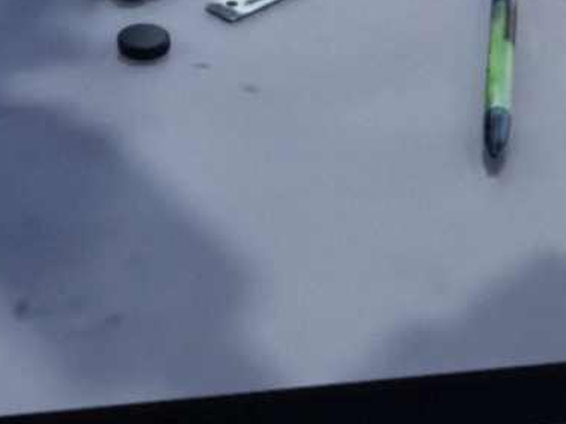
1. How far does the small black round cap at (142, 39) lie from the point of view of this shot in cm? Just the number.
38.3
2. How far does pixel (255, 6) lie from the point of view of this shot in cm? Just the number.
42.0
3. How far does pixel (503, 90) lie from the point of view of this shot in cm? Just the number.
35.2
